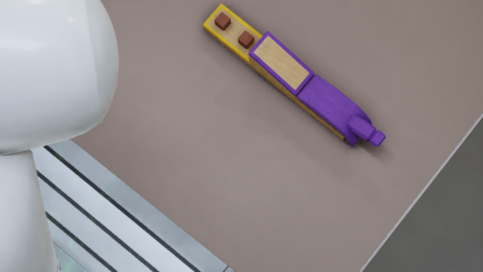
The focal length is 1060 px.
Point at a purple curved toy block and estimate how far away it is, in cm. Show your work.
Pixel: (356, 124)
Edge pixels: (306, 84), (377, 146)
Apparent size = sqrt((377 - 306)**2 + (146 - 84)**2) = 94 px
Real size ~ 9.7 cm
Distance from the camera = focal length * real size / apparent size = 1060 * 9.7 / 94 = 109.4 cm
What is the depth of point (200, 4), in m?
1.144
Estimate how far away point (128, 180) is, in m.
1.107
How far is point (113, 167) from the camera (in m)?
1.111
